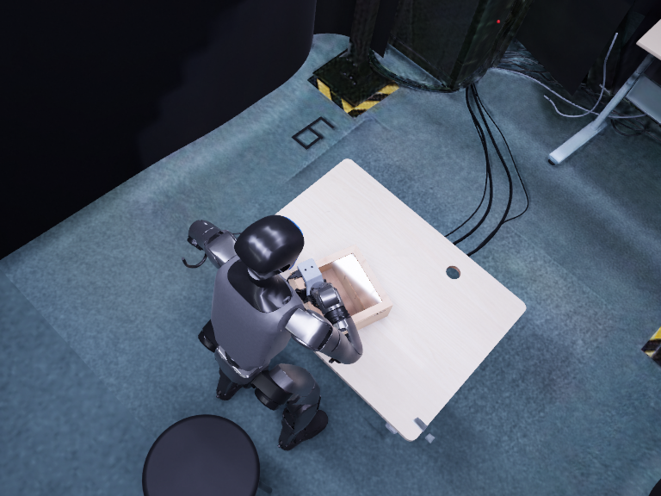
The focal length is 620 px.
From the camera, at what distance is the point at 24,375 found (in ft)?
7.567

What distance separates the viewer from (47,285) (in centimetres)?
248.5

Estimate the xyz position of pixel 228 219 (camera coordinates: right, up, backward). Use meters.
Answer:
(-0.450, 0.127, -2.727)

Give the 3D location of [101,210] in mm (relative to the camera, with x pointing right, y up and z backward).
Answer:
(-989, 162, -2676)

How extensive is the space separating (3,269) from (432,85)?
219.5cm

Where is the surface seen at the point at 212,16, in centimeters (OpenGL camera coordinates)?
(-43.4, 84.8, -226.9)

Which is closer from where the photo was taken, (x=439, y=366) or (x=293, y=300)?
(x=293, y=300)

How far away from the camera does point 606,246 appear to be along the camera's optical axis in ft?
9.461

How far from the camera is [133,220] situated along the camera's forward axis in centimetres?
267.1

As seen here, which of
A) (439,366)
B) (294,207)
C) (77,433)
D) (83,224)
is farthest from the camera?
(83,224)

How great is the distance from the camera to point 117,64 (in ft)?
6.956

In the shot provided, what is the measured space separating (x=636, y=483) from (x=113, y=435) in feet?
6.483

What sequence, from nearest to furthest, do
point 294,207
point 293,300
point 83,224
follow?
point 293,300 → point 294,207 → point 83,224

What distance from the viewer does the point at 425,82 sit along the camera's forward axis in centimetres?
326.0

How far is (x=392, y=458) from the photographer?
231.1cm

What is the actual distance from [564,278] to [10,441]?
91.47 inches

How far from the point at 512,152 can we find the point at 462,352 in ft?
5.052

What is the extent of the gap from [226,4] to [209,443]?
1555 mm

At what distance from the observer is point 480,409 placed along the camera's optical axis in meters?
2.440

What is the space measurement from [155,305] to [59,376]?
43.5cm

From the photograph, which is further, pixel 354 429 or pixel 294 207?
pixel 354 429

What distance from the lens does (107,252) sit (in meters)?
2.583

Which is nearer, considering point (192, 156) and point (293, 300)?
point (293, 300)
